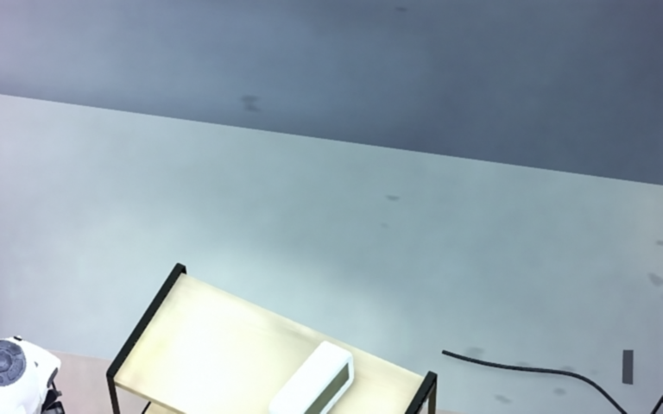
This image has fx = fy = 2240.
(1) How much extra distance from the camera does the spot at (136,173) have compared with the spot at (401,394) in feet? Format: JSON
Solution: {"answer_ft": 5.6}
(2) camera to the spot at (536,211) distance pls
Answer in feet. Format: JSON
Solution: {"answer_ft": 15.4}
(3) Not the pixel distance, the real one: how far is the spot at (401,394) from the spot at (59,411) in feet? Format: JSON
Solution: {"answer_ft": 1.6}
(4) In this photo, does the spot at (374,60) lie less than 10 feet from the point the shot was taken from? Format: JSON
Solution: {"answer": false}
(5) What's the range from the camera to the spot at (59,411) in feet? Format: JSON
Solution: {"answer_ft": 10.2}
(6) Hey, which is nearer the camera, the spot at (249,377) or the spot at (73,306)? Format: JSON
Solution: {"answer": "spot at (249,377)"}
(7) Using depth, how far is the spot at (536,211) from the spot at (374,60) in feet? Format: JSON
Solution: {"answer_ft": 1.7}
